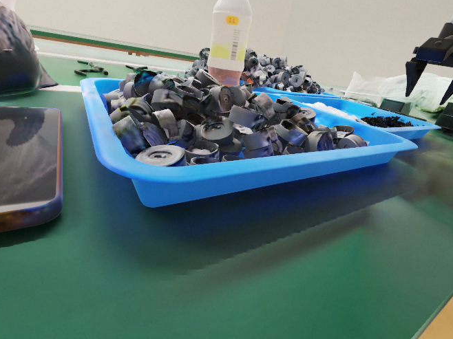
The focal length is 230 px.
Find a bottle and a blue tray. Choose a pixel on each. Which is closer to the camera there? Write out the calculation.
Bottle: pixel (235, 9), depth ≈ 44.4 cm
Blue tray: pixel (237, 178), depth ≈ 14.8 cm
Depths: 14.8 < 44.4
Closer: blue tray
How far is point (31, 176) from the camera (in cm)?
12.2
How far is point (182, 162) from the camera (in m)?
0.130
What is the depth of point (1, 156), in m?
0.134
